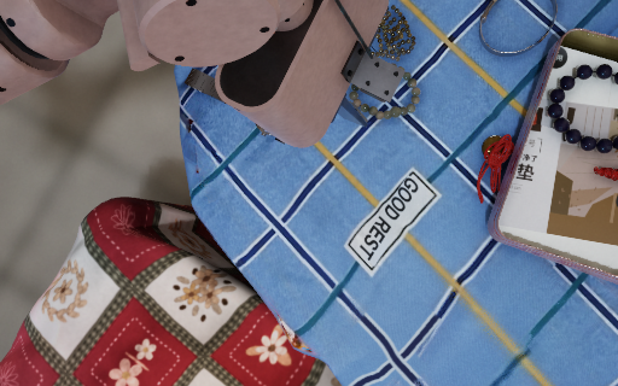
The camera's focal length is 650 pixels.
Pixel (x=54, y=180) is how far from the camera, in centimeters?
Depth: 133.6 centimetres.

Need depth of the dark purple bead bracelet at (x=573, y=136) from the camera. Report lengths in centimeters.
Maybe 59.3 centimetres.

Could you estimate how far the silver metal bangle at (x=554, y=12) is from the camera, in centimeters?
Approximately 62.5 centimetres.

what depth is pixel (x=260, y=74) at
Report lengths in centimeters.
Its depth is about 42.5 centimetres.

